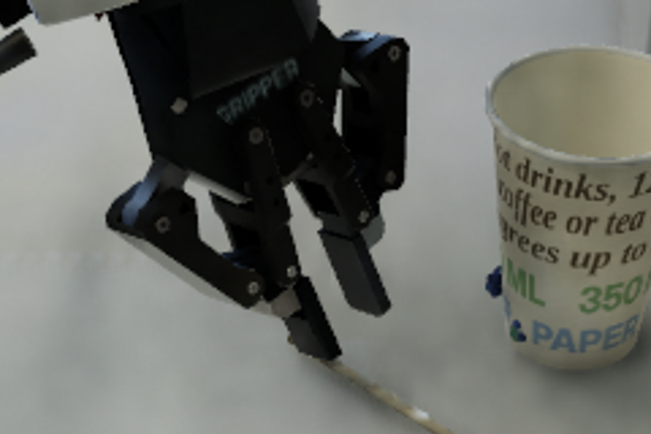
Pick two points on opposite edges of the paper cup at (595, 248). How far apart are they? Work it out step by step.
Actual size: about 13.2 cm
Edge pixels: (595, 46), (595, 368)
Size in pixels = 368 - 46 = 322 px
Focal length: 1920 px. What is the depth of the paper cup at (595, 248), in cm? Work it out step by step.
Depth = focal length * actual size / size in pixels = 1920 * 13.2 / 322 = 78.7 cm
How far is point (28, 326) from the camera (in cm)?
80.8
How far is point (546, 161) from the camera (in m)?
0.73
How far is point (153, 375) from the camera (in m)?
0.79
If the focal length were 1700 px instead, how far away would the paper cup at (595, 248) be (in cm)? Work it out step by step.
Depth = focal length * actual size / size in pixels = 1700 * 13.2 / 322 = 69.7 cm
